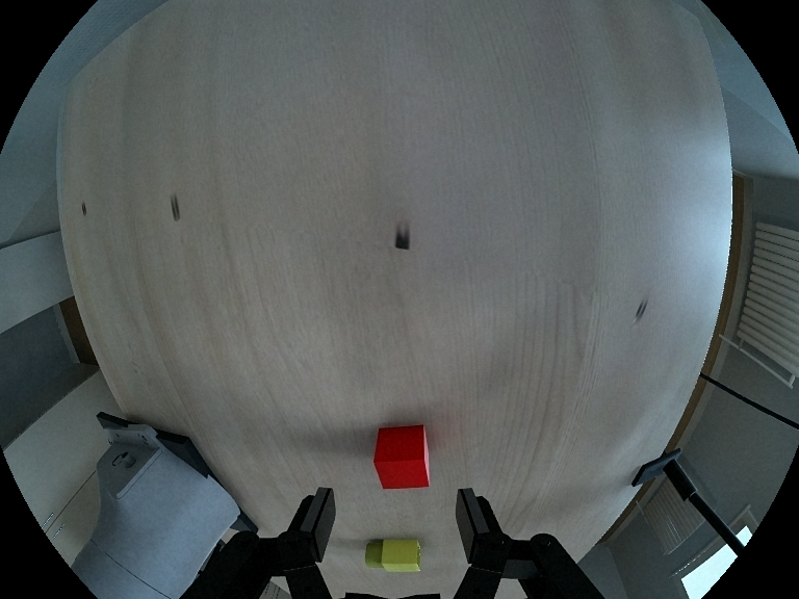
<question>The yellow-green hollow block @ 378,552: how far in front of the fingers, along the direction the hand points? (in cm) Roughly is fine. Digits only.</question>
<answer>10</answer>
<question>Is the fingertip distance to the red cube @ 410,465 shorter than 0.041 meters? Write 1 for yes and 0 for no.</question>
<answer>1</answer>
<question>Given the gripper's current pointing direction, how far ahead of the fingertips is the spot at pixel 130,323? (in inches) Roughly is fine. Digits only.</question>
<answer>2</answer>
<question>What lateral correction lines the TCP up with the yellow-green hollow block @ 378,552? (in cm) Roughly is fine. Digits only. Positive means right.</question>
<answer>-2</answer>
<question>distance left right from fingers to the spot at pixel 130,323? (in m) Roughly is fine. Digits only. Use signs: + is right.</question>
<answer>-0.22</answer>
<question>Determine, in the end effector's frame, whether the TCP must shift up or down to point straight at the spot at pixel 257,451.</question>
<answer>down</answer>
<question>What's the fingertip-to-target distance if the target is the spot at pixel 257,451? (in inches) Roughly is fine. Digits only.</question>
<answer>6</answer>
